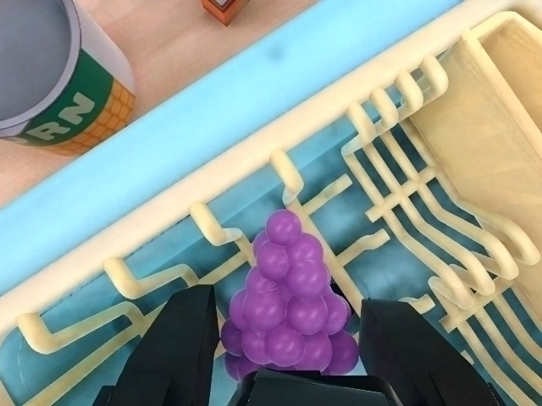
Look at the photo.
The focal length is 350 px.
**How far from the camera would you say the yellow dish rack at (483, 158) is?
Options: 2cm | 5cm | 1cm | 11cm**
11cm

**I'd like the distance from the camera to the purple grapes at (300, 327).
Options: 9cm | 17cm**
9cm

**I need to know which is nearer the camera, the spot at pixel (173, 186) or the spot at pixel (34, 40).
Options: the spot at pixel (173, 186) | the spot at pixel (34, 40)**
the spot at pixel (173, 186)

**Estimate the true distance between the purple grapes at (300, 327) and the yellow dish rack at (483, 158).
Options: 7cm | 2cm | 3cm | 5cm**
7cm

